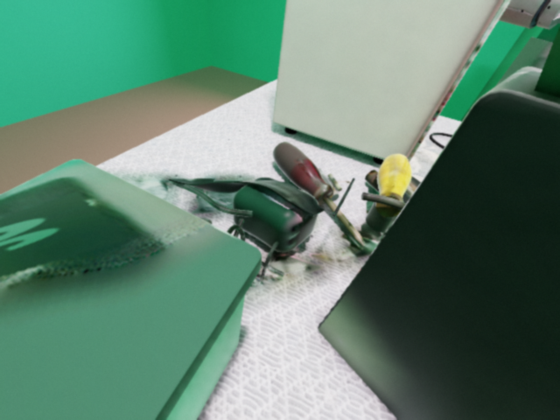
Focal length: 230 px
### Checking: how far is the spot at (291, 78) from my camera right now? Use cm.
about 25.9 cm

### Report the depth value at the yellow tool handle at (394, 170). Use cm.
about 19.7 cm

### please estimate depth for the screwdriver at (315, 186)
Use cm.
about 21.1 cm

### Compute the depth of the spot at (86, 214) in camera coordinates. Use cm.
about 8.1 cm

